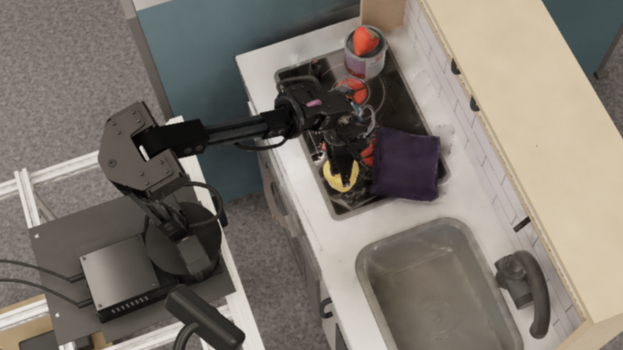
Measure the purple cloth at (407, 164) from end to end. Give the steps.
True span: about 9.8 cm
Endpoints: (373, 159), (438, 170)
Span in the image = sqrt((438 - 373)^2 + (170 - 159)^2) = 66 px
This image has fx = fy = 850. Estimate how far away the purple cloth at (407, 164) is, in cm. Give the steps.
Distance = focal length * true span / span in the image = 850 * 9.8 / 66 = 126.2 cm
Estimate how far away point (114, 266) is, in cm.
120.3
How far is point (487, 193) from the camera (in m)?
1.26
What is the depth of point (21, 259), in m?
1.92
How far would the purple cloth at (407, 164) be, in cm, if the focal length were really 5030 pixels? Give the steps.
Distance = focal length * true span / span in the image = 5030 * 9.8 / 66 = 746.9 cm
